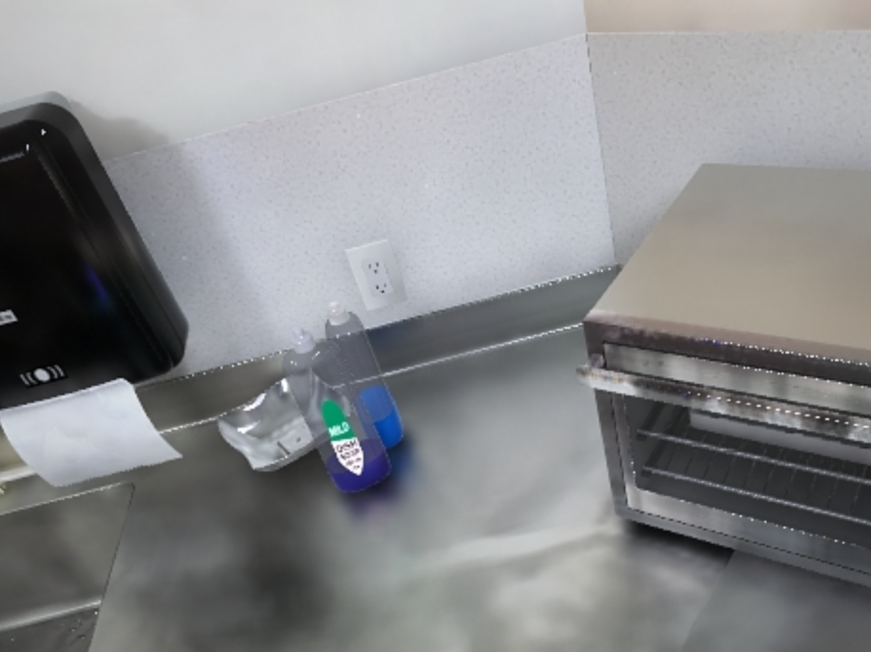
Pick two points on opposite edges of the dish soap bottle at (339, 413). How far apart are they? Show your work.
Real size ≈ 8.4 cm
Endpoints: (308, 427), (364, 403)
Apparent size = √((364 − 308)² + (427 − 403)²) = 61 px
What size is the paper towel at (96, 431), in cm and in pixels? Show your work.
Real size ≈ 19.2 cm
Endpoints: (17, 453), (148, 418)
Apparent size = √((148 − 17)² + (453 − 418)²) = 136 px
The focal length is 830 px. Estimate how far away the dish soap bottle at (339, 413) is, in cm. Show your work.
Distance from the camera = focal length × real size / apparent size = 830 × 8.4 / 61 = 114.3 cm
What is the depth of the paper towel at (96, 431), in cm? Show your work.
Distance from the camera = focal length × real size / apparent size = 830 × 19.2 / 136 = 117.2 cm
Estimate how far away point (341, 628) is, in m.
1.035
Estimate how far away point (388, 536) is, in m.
1.135
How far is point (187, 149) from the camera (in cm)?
114.3
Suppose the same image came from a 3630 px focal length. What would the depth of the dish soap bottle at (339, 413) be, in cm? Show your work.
Distance from the camera = focal length × real size / apparent size = 3630 × 8.4 / 61 = 499.9 cm
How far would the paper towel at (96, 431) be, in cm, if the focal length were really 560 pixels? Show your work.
Distance from the camera = focal length × real size / apparent size = 560 × 19.2 / 136 = 79.1 cm
